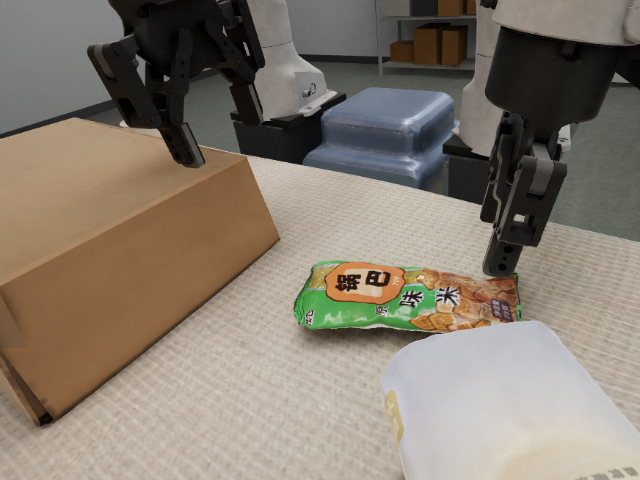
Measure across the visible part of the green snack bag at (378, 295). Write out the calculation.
Real size: about 19.3 cm
Opposite edges: (298, 293), (519, 300)
Size in pixels = sqrt((519 - 298)^2 + (300 - 293)^2) = 221 px
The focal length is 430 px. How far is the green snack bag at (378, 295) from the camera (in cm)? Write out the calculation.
Distance = focal length * real size / size in pixels = 430 * 19.3 / 221 = 37.6 cm
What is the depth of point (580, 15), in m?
0.224
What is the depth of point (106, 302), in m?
0.339
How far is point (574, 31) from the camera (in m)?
0.229
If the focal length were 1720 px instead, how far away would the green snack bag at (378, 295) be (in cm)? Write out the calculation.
Distance = focal length * real size / size in pixels = 1720 * 19.3 / 221 = 150.2 cm
